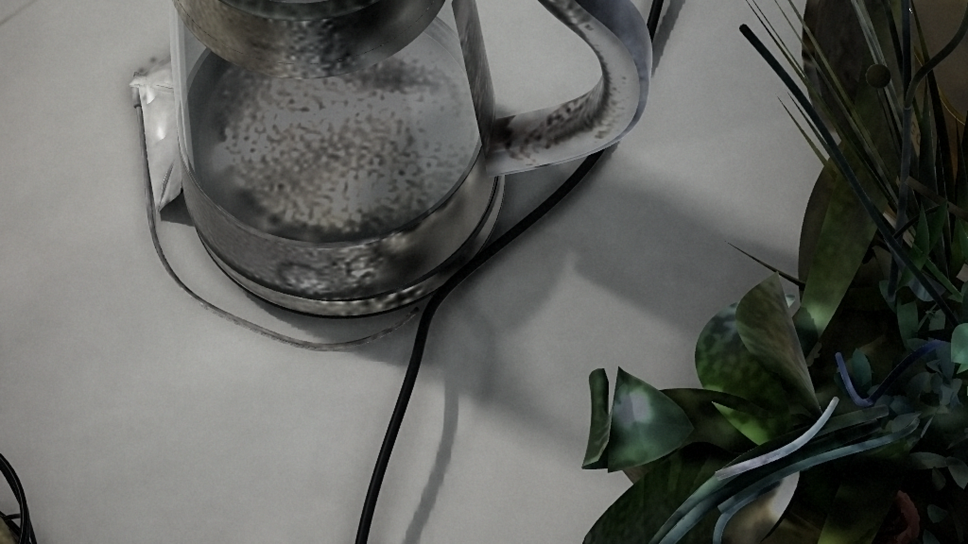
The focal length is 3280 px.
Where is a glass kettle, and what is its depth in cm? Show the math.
Location: (302, 105)
Endpoints: (178, 149), (602, 149)
Size in pixels = 602 - 178 = 424 px
True size: about 20.5 cm
Depth = focal length * true size / size in pixels = 3280 * 20.5 / 424 = 158.6 cm
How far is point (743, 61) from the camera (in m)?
1.70
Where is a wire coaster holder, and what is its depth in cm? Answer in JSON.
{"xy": [25, 515], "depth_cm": 149.0}
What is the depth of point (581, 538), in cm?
156.6
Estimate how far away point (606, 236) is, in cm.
165.1
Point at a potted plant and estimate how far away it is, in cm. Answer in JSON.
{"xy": [868, 462], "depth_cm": 138.1}
